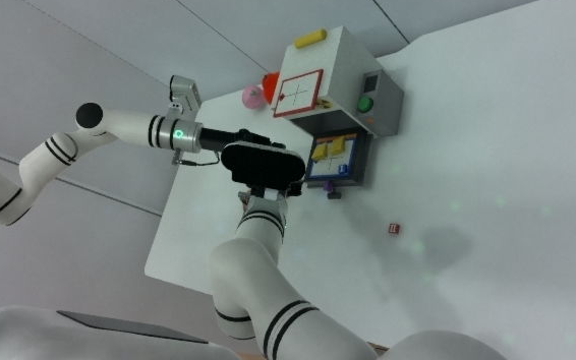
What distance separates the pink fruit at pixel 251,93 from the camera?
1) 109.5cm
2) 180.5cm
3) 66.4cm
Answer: 1
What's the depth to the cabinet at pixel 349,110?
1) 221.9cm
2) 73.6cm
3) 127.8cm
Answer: 2
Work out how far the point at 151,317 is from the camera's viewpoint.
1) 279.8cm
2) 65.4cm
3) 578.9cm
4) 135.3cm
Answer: 4
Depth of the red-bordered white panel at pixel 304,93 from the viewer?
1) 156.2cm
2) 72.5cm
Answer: 2
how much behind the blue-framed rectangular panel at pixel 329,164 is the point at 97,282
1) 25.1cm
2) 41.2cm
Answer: 2
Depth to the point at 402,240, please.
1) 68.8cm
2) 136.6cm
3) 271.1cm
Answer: 1
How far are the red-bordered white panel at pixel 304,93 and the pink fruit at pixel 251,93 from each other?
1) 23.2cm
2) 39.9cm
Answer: 2
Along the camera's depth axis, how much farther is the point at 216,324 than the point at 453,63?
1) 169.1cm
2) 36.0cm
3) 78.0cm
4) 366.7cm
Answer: 3
